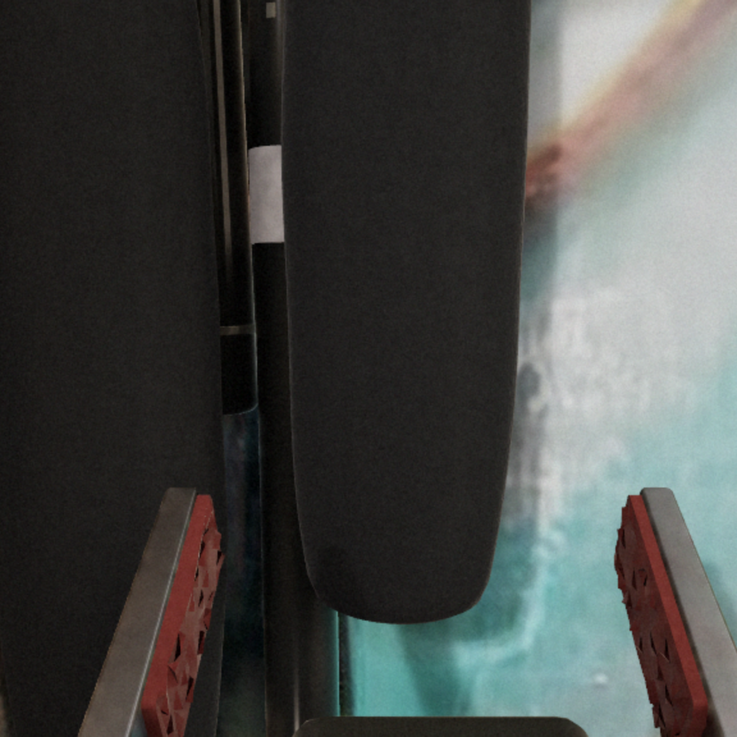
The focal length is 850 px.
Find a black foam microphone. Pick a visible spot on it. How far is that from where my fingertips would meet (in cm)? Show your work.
Where the fingertips would meet: at (418, 526), depth ≈ 14.8 cm
Black foam microphone: at (411, 136), depth ≈ 17.1 cm
Forward = object depth - fingertip depth = 17.1 - 14.8 = 2.3 cm
Right of the fingertips ≈ -0.1 cm
Down from the fingertips ≈ -7.4 cm
Distance = √(forward² + right² + down²) = √(2.3² + (-0.1)² + (-7.4)²) = 7.7 cm
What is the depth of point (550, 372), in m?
0.222
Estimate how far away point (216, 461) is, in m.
0.205
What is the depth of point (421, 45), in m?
0.169
